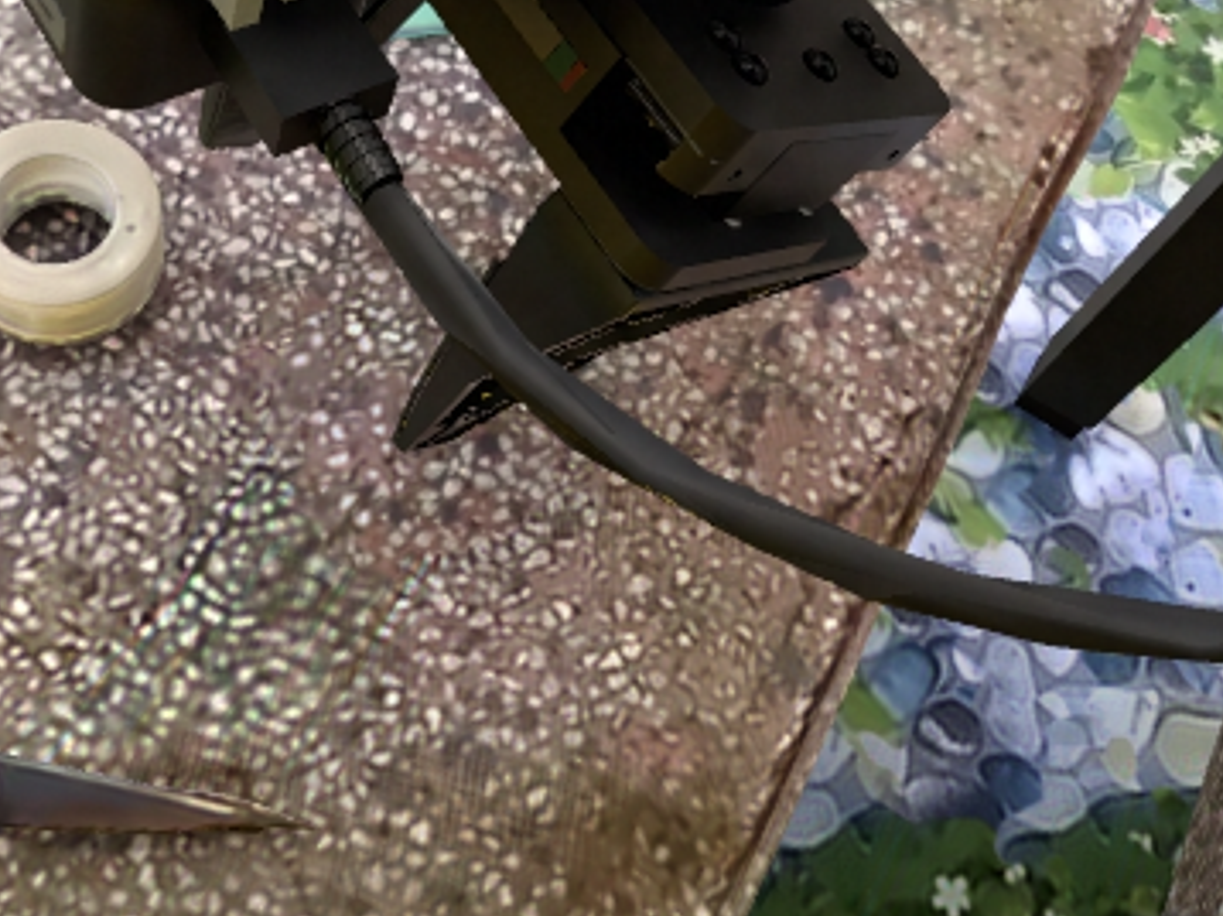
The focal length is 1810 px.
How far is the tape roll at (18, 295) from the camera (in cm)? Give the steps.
True size ≈ 4.5 cm
Edges: (52, 120), (52, 345)
Apparent size = 345 − 120 = 225 px
Distance = focal length × true size / apparent size = 1810 × 4.5 / 225 = 36.2 cm
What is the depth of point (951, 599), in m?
0.189
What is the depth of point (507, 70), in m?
0.252
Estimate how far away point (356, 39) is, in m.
0.215
